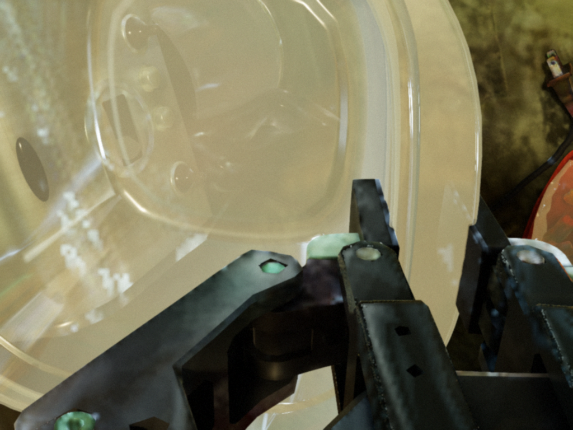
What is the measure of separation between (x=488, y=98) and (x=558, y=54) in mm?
62

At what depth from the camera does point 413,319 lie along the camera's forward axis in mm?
99

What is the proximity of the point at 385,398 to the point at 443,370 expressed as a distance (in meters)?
0.01

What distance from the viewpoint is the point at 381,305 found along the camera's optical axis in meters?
0.10

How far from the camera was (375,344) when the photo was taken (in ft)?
0.30

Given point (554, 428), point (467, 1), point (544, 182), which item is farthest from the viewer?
point (544, 182)

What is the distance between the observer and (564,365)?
3.58 inches

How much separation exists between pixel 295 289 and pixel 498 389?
0.04 metres

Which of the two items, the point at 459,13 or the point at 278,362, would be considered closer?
the point at 278,362

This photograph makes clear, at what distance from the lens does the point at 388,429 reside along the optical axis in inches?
3.09

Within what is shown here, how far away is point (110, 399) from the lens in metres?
0.09

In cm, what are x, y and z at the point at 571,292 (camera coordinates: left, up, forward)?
(-5.0, -1.4, 11.4)

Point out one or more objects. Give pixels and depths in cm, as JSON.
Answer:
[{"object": "power cord", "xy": [561, 88], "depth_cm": 48.6}]

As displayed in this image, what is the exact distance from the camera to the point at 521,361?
0.358ft

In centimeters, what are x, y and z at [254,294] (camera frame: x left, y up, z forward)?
(0.5, -1.3, 11.1)

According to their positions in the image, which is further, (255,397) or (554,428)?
(255,397)

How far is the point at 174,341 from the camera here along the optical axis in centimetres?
9.9

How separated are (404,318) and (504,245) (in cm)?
4.6
